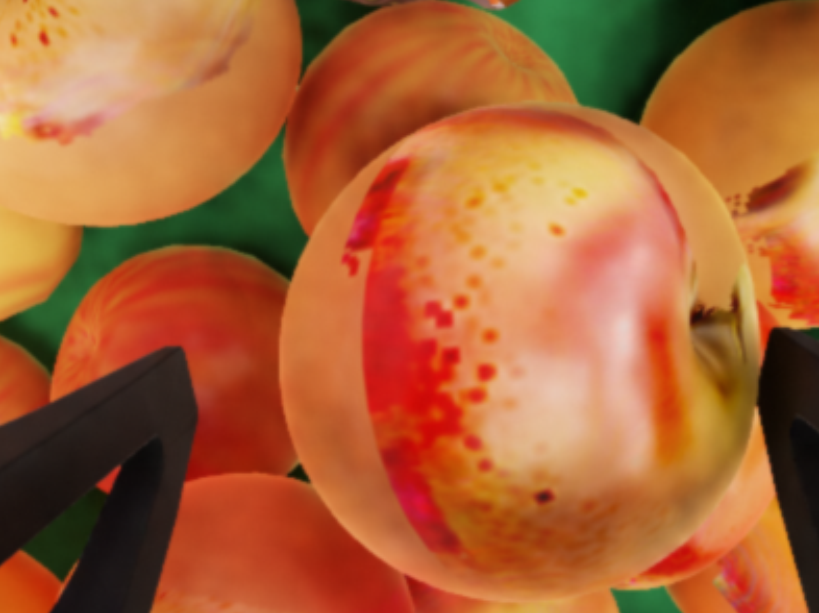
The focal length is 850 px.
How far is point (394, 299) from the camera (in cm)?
10.9
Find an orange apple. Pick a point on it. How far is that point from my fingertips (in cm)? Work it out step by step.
Where the fingertips would meet: pixel (476, 370), depth ~ 13.3 cm
Orange apple: pixel (505, 288), depth ~ 10.5 cm
Ahead = object depth - fingertip depth = 10.5 - 13.3 = -2.8 cm
Right of the fingertips ~ 0.4 cm
Down from the fingertips ~ -1.3 cm
Total distance = sqrt(ahead**2 + right**2 + down**2) = sqrt((-2.8)**2 + 0.4**2 + (-1.3)**2) = 3.1 cm
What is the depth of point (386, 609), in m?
0.167
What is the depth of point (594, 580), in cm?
12.3
